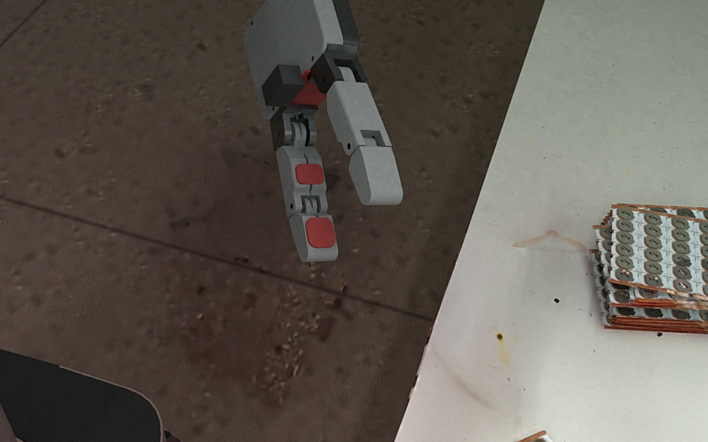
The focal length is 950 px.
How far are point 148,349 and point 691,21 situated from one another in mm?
1206

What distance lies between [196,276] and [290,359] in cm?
30.4

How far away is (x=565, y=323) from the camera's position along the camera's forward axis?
106.7cm

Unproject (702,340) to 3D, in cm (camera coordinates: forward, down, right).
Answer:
(105.7, 13.4, 38.9)

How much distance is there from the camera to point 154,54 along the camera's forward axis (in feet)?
8.59

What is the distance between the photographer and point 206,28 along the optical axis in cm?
270.7

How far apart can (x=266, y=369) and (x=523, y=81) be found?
2.839 feet

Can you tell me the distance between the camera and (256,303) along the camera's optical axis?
2040 millimetres

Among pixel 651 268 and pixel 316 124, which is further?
pixel 316 124

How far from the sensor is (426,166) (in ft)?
7.71

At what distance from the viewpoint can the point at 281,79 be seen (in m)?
0.90

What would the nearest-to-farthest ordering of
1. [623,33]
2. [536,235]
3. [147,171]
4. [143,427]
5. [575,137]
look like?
[536,235]
[575,137]
[623,33]
[143,427]
[147,171]

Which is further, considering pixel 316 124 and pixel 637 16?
pixel 316 124

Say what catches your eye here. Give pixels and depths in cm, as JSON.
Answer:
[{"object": "filled circuit board", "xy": [693, 306], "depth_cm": 101.0}]

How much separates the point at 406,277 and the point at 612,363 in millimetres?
1084

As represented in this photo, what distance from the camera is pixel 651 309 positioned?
1.05m

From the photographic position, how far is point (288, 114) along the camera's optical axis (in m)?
0.96

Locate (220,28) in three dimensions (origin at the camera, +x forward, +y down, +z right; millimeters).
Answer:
(2709, -550, -380)
